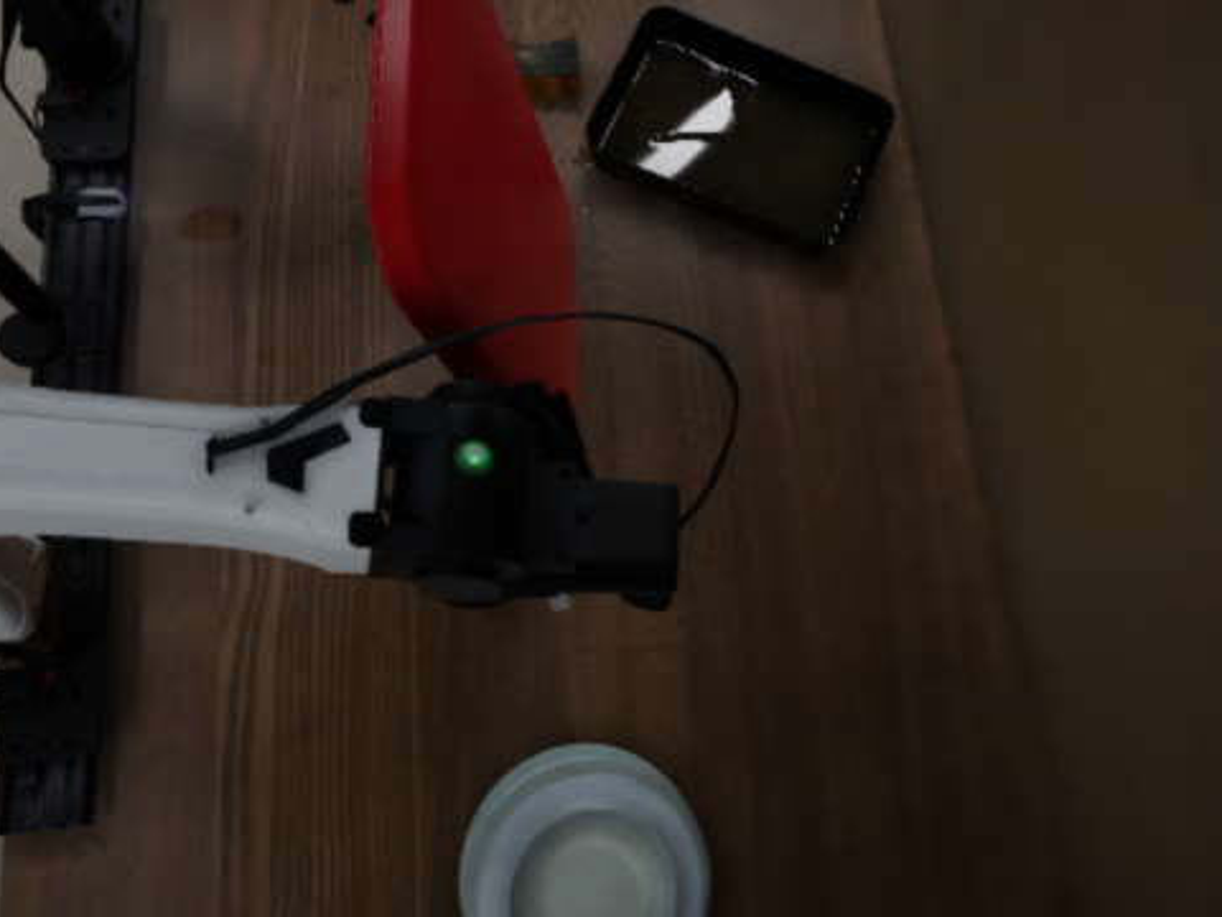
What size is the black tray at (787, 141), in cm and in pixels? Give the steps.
Actual size: about 27.1 cm
Opposite edges: (611, 78), (867, 186)
Size in pixels = sqrt((867 - 611)^2 + (186 - 78)^2) = 278 px
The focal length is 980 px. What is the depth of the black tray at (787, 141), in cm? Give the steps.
Distance = focal length * actual size / size in pixels = 980 * 27.1 / 278 = 95.5 cm
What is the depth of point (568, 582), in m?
0.471
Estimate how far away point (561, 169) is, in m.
0.939
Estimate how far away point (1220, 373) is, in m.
0.590
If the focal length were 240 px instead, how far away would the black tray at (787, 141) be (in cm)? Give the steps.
Distance = focal length * actual size / size in pixels = 240 * 27.1 / 278 = 23.4 cm
